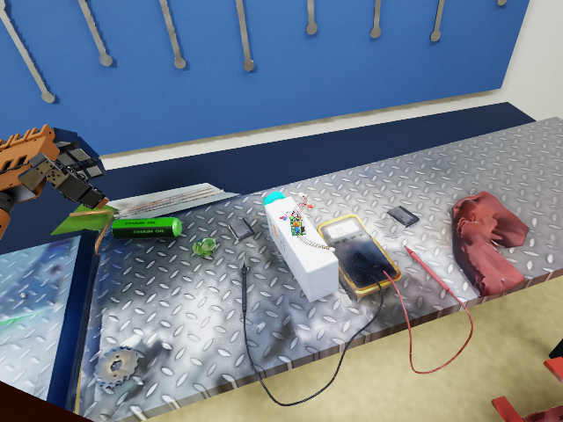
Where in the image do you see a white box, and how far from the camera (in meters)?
[316, 284], 0.650 meters

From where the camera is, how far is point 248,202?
921 mm

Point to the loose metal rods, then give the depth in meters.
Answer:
[153, 205], 0.929 meters

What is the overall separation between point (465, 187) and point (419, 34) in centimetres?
51.5

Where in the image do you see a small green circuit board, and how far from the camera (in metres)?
[298, 225], 0.697 metres

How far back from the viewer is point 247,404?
4.132 feet

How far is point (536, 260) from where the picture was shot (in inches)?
27.95

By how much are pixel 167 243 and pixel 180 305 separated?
182 millimetres

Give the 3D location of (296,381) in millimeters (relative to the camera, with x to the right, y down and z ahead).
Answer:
(53, 616, 1305)

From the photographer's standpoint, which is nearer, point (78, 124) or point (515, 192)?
point (515, 192)

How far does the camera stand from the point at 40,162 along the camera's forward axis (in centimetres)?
57.6

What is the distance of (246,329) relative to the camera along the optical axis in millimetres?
656

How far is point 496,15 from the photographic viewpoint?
3.568ft

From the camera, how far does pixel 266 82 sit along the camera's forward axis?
110.0 cm

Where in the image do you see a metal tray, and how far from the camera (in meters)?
(212, 200), 0.922 meters

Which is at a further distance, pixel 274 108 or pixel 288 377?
pixel 288 377

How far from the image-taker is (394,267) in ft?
2.226

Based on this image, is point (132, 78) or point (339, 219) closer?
point (339, 219)

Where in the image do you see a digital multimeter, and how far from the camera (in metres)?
[360, 261], 0.697 metres

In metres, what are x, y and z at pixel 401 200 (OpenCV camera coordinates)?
(0.291, -0.025, 0.874)

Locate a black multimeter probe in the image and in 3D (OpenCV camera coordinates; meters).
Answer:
(244, 281), at (-0.075, 0.142, 0.722)

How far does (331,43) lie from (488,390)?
4.091 feet

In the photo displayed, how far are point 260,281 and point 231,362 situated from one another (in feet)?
0.561
